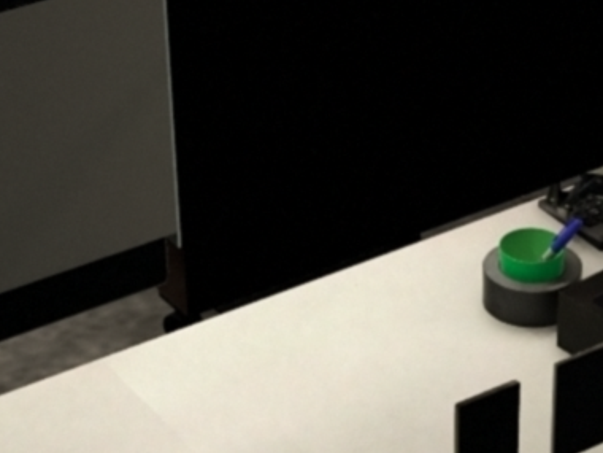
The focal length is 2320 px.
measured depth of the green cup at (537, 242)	9.0 ft
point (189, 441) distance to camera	8.3 ft
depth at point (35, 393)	8.6 ft
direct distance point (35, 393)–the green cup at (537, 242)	2.0 ft
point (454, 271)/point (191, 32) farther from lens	point (454, 271)
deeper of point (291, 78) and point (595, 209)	point (595, 209)
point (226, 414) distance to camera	8.4 ft
